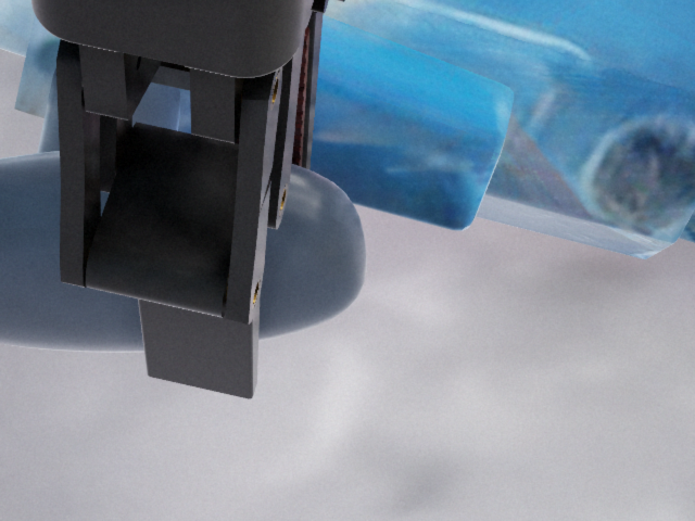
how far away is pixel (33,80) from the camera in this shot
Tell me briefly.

Depth: 45.5 cm.

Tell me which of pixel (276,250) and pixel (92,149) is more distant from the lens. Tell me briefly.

Probably pixel (276,250).

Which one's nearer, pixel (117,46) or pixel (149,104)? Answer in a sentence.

Pixel (117,46) is closer to the camera.

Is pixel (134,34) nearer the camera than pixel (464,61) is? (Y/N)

Y

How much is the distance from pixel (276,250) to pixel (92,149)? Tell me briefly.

Roughly 8.4 cm in a straight line.

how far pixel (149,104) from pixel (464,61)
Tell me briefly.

7.9 cm

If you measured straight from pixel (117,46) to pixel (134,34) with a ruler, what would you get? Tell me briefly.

0.4 cm or so.

